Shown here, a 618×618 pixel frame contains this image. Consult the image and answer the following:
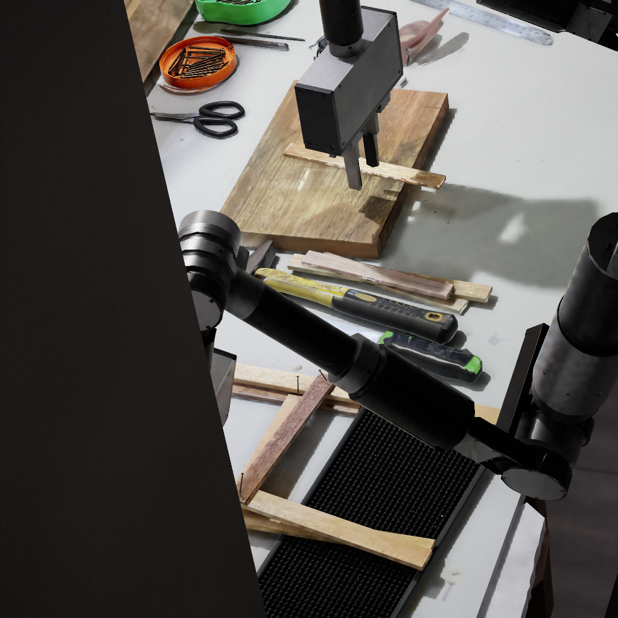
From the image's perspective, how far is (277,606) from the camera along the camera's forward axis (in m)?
1.84

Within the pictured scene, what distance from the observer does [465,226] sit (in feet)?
7.30

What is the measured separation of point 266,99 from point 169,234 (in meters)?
1.20

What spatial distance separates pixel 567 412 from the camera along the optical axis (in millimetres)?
1635

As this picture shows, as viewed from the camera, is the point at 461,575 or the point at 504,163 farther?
the point at 504,163

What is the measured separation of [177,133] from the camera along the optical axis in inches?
95.61

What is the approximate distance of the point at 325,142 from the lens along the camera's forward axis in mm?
2099

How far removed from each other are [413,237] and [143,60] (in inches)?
19.09

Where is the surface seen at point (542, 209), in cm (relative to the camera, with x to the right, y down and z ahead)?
(26.0, -11.1, 222.9)

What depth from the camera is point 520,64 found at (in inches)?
95.99

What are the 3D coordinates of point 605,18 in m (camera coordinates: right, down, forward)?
(0.309, -0.302, 2.078)

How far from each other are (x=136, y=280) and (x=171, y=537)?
0.21m

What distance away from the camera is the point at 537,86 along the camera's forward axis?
240.0 cm

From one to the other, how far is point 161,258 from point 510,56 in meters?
1.26

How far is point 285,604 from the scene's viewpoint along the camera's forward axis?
1.84 metres

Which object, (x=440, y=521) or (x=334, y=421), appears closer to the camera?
(x=440, y=521)

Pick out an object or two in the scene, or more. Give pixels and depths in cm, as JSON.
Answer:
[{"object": "pale pink wood strip", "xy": [426, 283], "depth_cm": 213.3}, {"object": "yellow handled hammer", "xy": [399, 317], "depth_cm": 209.3}, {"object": "dark metal rod", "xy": [264, 43], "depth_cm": 253.4}, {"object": "folded red sandpaper", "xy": [421, 31], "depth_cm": 247.1}, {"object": "steel ruler", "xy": [546, 37], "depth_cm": 246.9}]

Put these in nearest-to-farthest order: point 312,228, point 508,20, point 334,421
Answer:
point 334,421 → point 312,228 → point 508,20
